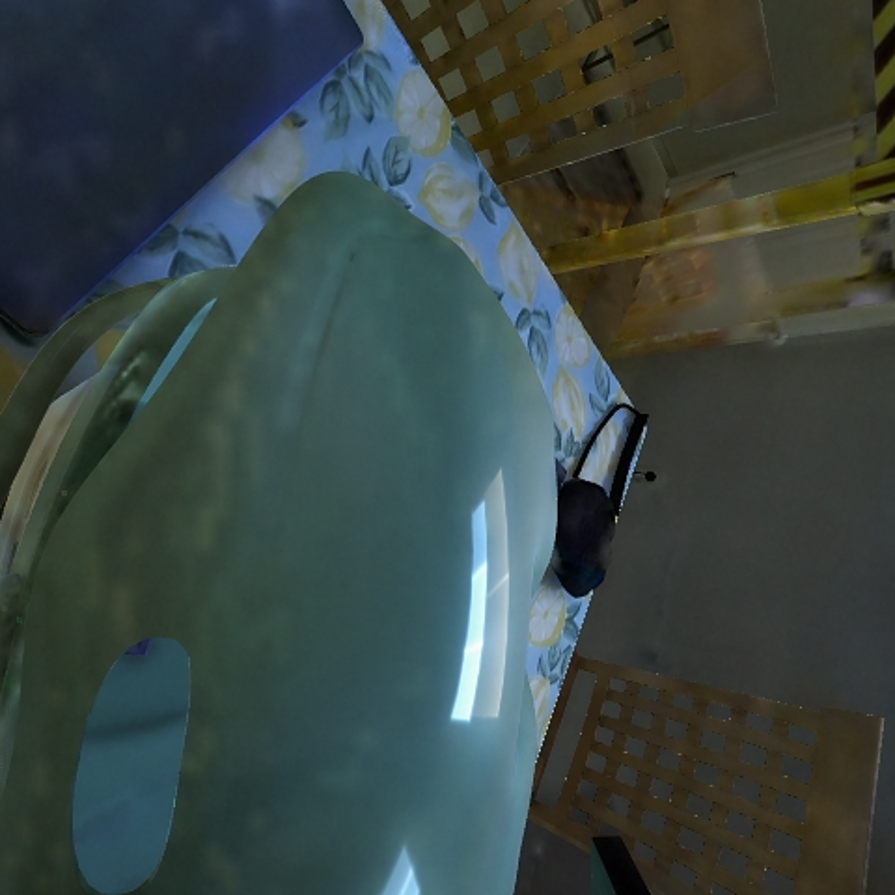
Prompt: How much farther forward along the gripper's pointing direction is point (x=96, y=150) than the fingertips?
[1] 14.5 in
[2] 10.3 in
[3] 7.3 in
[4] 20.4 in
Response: 3

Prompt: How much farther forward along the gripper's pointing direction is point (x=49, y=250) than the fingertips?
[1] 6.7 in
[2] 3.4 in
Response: 1

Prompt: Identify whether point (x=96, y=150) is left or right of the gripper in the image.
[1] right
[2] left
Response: 2

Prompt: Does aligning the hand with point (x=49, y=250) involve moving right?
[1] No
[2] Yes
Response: 1

